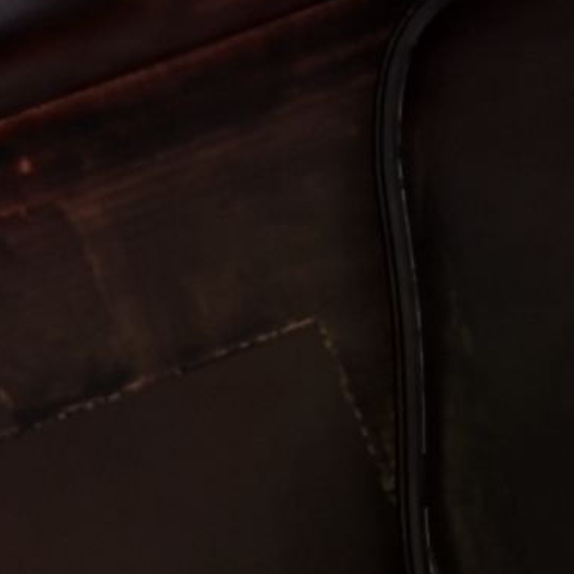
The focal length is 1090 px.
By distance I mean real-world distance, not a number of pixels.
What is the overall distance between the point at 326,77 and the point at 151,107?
0.024 meters

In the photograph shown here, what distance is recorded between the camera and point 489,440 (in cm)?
14.3

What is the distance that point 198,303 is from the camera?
0.476 ft

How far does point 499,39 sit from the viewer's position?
14.9 centimetres

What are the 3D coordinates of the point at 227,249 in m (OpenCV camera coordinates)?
(-0.008, -0.005, 0.146)

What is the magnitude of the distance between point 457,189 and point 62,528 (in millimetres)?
69

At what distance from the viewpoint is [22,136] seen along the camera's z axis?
0.147 meters

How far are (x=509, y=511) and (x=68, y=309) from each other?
6.4 cm

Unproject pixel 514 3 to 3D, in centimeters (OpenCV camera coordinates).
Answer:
(3.1, -3.8, 15.0)

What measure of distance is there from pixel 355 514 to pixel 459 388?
21mm

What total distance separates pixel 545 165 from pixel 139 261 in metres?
0.056

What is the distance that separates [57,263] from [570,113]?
0.234 feet

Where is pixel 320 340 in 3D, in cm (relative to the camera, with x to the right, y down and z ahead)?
(0.4, 0.7, 14.5)

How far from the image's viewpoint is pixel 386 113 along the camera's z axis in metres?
0.142

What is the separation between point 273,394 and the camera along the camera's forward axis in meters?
0.144

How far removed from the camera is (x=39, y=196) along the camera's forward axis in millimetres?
147

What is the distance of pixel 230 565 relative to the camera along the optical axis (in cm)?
14.1

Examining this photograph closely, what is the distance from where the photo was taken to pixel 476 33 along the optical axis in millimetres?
150
